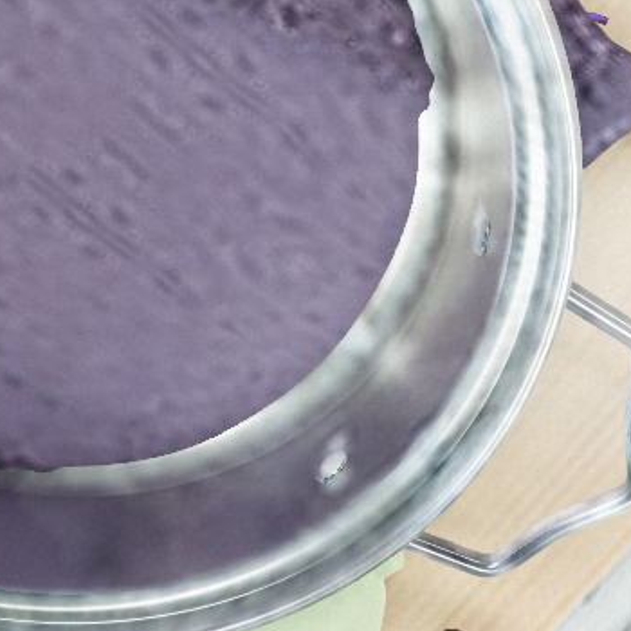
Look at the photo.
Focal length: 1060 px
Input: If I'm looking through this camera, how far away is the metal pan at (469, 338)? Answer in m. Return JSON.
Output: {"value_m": 0.115}
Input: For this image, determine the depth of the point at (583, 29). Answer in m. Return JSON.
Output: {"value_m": 0.120}
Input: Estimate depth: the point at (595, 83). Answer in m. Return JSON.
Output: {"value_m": 0.124}
